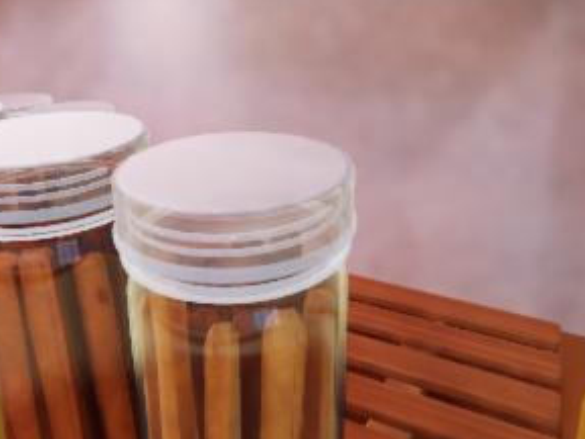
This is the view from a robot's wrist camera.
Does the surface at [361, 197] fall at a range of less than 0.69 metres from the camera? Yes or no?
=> yes
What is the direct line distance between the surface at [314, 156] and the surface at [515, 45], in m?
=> roughly 0.306 metres
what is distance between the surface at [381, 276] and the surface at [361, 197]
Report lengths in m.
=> roughly 0.074 metres
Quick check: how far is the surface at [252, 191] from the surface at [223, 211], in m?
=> roughly 0.010 metres
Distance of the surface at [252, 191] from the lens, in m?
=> roughly 0.109 metres
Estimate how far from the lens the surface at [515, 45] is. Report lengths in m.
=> roughly 0.370 metres
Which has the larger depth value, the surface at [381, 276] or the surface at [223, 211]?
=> the surface at [381, 276]
